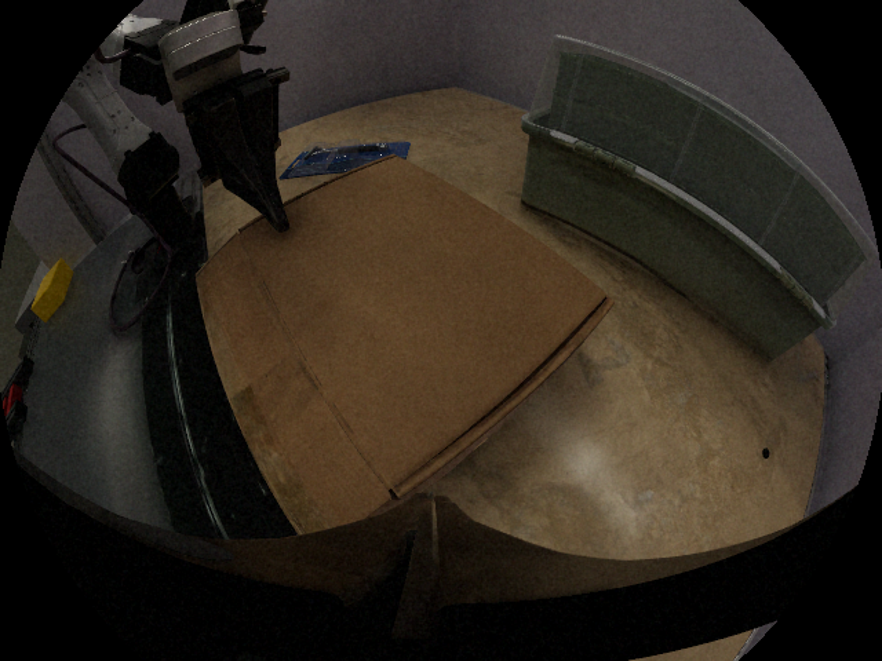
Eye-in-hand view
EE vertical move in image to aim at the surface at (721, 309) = Up.
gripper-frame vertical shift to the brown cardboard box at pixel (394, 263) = Up 5 centimeters.
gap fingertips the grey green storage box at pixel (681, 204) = 30 centimeters.
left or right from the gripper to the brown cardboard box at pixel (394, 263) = Left.
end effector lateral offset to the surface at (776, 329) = Right 38 centimeters.
